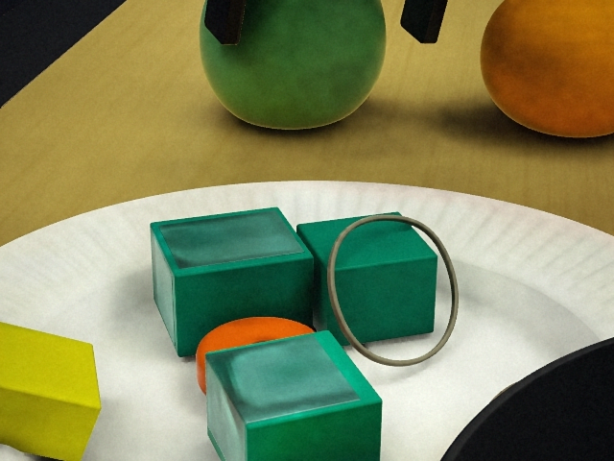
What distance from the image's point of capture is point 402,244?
0.36 m

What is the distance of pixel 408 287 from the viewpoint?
1.161ft

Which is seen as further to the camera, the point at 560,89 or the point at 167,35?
the point at 167,35

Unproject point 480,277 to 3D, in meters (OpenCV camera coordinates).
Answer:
(0.054, 0.014, 0.382)

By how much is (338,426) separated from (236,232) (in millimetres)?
93

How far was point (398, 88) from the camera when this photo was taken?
22.50 inches

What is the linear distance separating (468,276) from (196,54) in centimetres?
27.6

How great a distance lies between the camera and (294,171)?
48.1 centimetres

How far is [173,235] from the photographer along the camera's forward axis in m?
0.36

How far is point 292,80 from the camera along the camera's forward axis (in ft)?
1.62

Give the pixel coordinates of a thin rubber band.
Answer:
(358,348)

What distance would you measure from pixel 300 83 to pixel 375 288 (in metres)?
0.16

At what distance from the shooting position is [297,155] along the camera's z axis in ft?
1.63

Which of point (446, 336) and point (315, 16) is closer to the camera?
point (446, 336)

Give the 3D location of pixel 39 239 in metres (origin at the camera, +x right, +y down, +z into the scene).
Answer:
(-0.083, 0.003, 0.384)

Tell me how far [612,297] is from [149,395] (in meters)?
0.14

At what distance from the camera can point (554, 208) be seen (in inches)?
17.76

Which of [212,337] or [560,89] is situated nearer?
[212,337]
